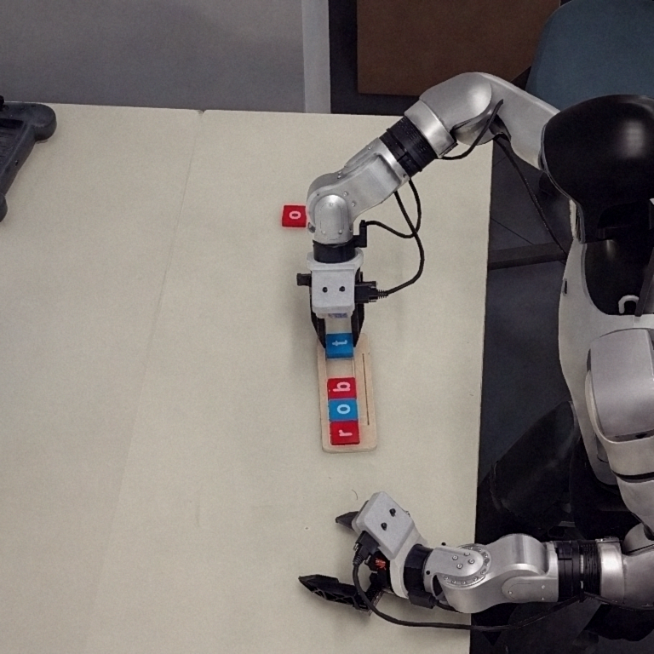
At what distance from the camera does the spot at pixel 452,382 appear? Tell me briefly.
=> Roughly 202 centimeters from the viewpoint.
How far from the camera would you say the spot at pixel 263,649 is? Tell me briefly.
=> The camera is 178 centimeters from the spot at pixel 263,649.
Which of the spot at pixel 195,368 or the spot at pixel 646,44 is the shorter distance from the camera? Tell me briefly.
=> It's the spot at pixel 195,368.
From this vantage point, how far off is the spot at pixel 576,98? Tell me briefly.
=> That's 273 centimeters.
Let me know the depth of the spot at pixel 456,193. Tell me briefly.
=> Roughly 224 centimeters from the viewpoint.
